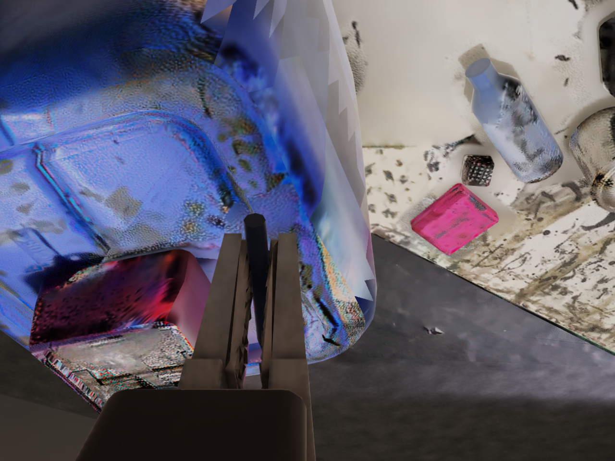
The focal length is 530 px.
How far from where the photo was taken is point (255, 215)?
12.6 centimetres

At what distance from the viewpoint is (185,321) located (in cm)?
26.6

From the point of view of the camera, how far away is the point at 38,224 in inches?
10.64

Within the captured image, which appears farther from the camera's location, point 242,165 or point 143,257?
point 143,257

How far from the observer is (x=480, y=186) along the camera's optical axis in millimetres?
688

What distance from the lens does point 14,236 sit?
0.276 metres

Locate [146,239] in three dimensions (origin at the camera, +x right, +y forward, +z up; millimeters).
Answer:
(-84, 280, -5)

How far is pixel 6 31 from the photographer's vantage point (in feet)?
0.787

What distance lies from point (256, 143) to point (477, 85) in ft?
1.314

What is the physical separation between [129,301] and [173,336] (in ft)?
0.091

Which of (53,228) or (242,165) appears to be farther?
(53,228)

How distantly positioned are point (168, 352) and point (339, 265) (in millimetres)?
103

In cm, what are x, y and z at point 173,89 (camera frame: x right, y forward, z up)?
(-5.4, 21.5, 5.7)

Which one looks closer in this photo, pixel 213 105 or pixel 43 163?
pixel 213 105

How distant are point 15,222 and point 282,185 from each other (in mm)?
137

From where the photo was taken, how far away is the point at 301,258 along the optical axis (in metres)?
0.285

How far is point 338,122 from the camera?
1.195 ft
